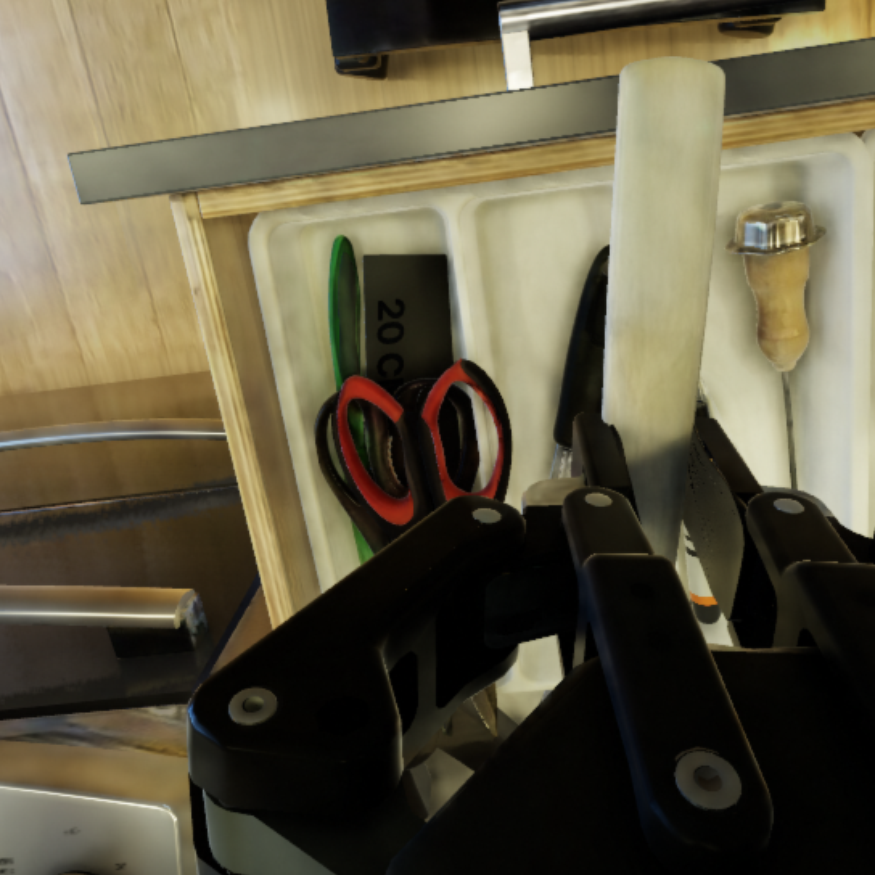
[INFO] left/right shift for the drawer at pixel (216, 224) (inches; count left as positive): +6.2
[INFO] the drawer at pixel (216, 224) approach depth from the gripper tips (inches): 6.9
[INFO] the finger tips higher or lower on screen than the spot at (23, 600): higher
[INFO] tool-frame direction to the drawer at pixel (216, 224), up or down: up
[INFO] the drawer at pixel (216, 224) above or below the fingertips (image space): above
